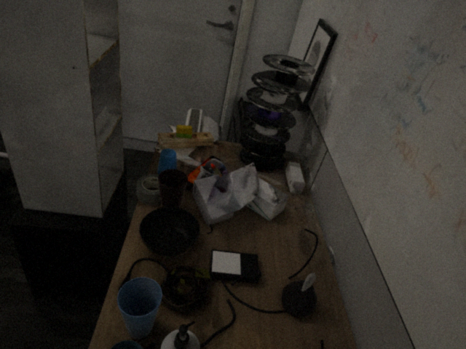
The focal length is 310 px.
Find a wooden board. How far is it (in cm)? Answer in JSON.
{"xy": [196, 140], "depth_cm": 130.2}
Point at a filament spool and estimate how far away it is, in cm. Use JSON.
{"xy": [261, 161], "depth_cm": 132.7}
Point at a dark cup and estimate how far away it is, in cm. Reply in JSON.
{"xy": [170, 195], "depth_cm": 93.9}
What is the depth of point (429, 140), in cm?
63.7
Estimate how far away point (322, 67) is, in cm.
128.6
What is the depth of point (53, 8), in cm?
78.0
